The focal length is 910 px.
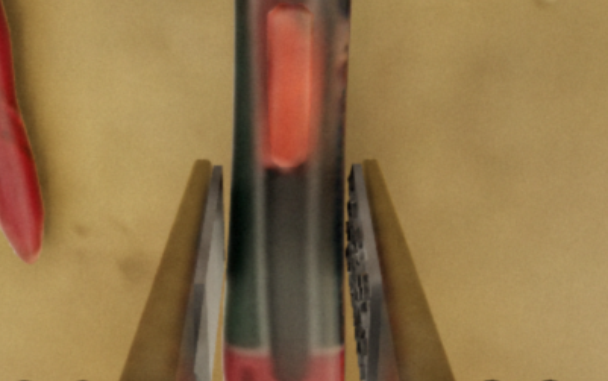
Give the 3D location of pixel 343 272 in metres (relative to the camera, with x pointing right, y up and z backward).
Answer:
(0.009, -0.018, -0.204)

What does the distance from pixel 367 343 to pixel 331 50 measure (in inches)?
2.15

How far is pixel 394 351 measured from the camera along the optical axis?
0.142 metres

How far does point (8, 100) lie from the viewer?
0.782ft

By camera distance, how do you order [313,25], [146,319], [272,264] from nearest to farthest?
1. [146,319]
2. [313,25]
3. [272,264]

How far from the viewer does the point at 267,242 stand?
0.194 meters

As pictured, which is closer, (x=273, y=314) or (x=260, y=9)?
(x=260, y=9)

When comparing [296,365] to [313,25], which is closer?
[313,25]

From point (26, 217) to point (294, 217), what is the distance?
103 millimetres

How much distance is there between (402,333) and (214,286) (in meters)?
0.049

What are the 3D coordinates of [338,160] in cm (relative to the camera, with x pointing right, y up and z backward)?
(0.7, 0.6, -18.5)

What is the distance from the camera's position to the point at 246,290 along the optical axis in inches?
7.94

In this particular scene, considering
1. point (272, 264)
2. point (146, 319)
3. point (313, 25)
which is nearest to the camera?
point (146, 319)

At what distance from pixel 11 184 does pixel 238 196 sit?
91mm

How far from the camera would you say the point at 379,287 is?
16.0 cm

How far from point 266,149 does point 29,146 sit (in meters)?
0.098

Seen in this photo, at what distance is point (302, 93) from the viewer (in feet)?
0.572

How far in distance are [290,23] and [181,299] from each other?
0.177ft

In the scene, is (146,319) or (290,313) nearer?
(146,319)

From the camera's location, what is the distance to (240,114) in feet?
0.589

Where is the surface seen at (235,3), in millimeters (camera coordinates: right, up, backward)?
(-13, 35, -168)

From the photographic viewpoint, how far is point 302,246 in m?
0.194

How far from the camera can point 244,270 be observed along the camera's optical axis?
0.199m
